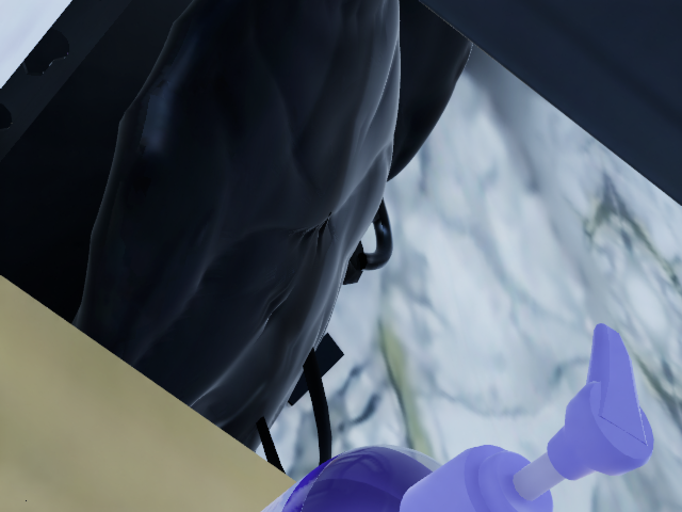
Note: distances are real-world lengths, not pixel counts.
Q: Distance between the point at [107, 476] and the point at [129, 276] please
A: 14.9 inches.
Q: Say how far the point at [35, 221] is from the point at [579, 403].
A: 32.6 inches.
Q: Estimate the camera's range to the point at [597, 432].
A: 14.4 inches.
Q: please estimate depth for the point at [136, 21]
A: 53.4 inches.
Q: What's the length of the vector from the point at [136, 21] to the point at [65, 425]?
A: 33.5 inches.
